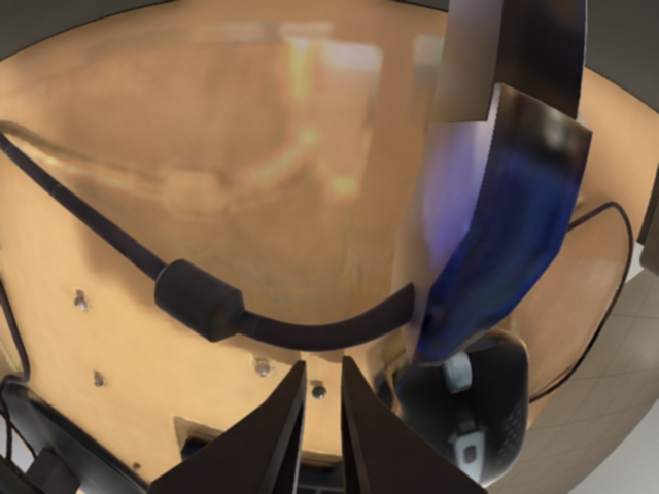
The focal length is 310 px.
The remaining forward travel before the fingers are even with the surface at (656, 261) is 0.096 metres.
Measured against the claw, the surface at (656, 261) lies right.
